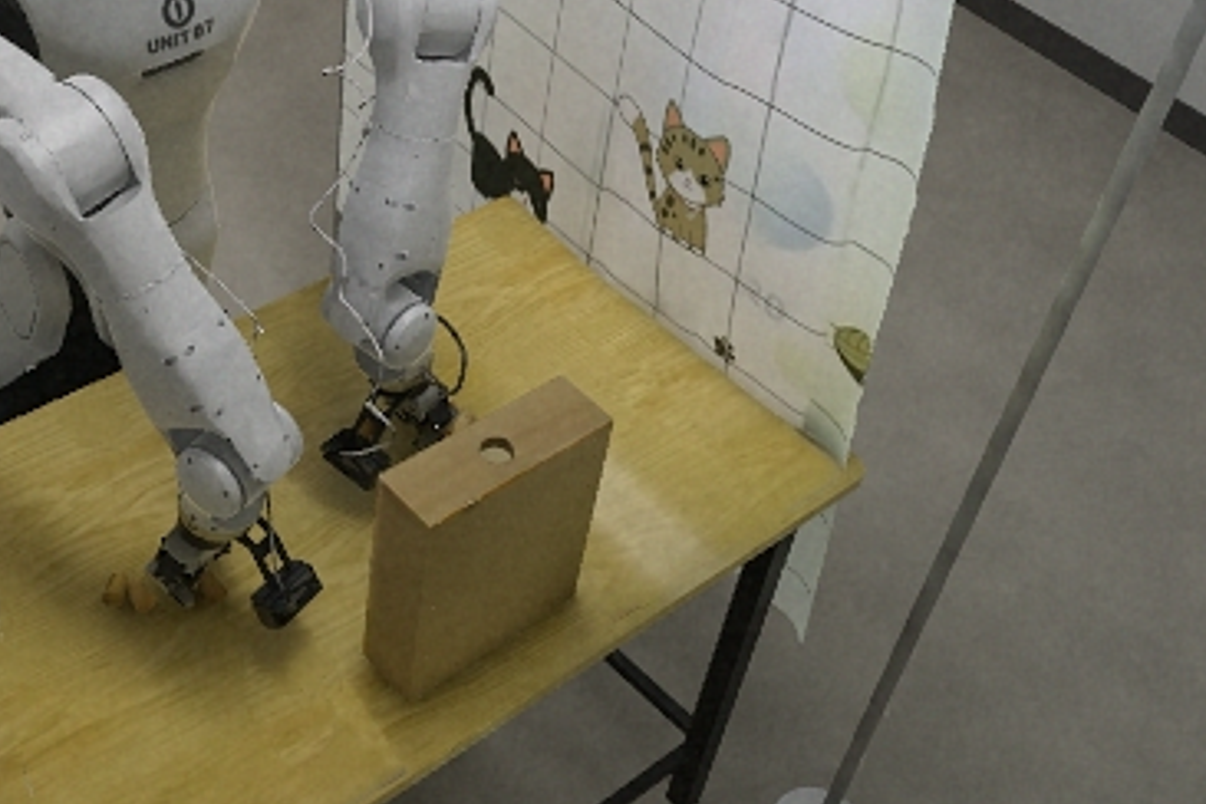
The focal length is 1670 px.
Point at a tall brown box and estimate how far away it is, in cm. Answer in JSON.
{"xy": [439, 522], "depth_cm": 145.0}
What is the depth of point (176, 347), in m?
1.407
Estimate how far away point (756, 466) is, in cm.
189.9
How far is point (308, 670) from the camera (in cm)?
164.7
